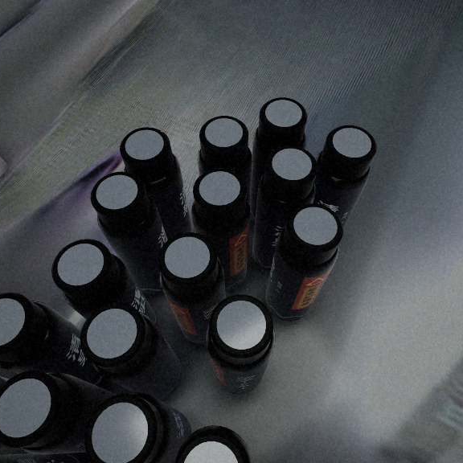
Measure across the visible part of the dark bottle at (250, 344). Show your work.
Physical size ≈ 3.2 cm
Endpoints: (206, 344), (274, 344)
Apparent size = 274 - 206 = 68 px
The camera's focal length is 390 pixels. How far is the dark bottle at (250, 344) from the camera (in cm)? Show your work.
Distance = focal length * physical size / apparent size = 390 * 3.2 / 68 = 18.4 cm
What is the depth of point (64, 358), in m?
0.199
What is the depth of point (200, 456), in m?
0.144
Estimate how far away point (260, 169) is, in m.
0.252
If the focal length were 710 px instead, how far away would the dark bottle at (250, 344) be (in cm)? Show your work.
Distance = focal length * physical size / apparent size = 710 * 3.2 / 68 = 33.4 cm
